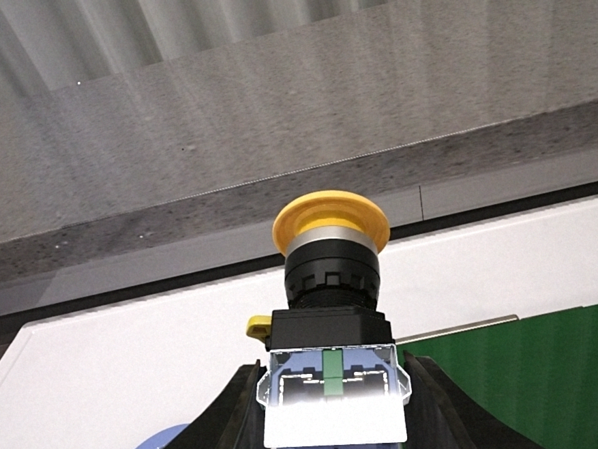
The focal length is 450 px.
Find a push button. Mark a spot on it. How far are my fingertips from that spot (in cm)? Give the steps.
Where the fingertips would meet: pixel (334, 377), depth ≈ 12.1 cm
Push button: pixel (341, 389), depth ≈ 10.3 cm
Forward = object depth − fingertip depth = 10.3 − 12.1 = -1.8 cm
Right of the fingertips ≈ 0.2 cm
Down from the fingertips ≈ -0.1 cm
Distance = √(forward² + right² + down²) = √((-1.8)² + 0.2² + (-0.1)²) = 1.8 cm
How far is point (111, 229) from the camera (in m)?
0.369
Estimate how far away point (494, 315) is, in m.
0.322
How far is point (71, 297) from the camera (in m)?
0.440
